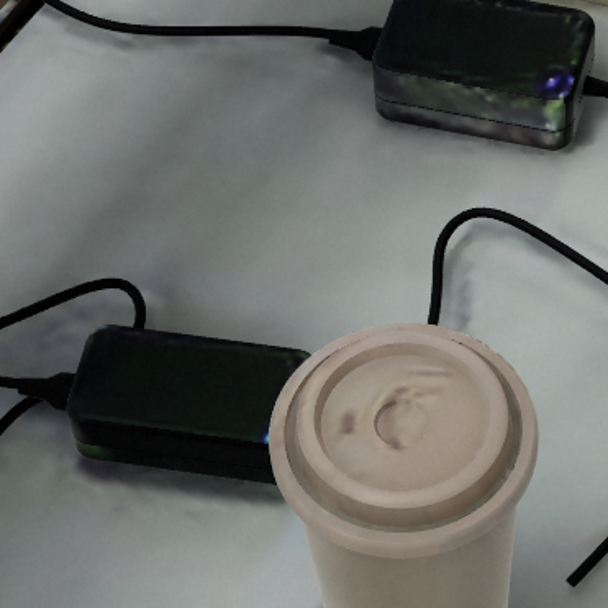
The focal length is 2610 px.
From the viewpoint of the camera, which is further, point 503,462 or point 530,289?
point 530,289

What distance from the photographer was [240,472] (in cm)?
98.8

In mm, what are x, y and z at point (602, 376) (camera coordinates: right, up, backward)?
(116, -28, -1012)

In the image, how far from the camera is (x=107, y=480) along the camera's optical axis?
100.0cm

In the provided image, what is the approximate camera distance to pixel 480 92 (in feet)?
3.47

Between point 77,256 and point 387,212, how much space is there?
0.419ft

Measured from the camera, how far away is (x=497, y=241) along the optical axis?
1054 millimetres

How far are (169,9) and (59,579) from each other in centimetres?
28.6

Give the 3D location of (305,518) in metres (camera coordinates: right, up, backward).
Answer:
(0.001, -0.067, -0.811)

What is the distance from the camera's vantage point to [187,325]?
104.1cm

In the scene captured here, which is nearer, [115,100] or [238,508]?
[238,508]

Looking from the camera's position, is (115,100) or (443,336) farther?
(115,100)

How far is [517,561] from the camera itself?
3.172 feet

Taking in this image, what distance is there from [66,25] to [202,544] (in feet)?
0.90

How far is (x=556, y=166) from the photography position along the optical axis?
1074 mm

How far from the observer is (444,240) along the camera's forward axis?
3.408ft

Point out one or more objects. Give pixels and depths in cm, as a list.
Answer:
- black power adapter (179, 428): 97.5 cm
- beige lidded cup (413, 569): 82.2 cm
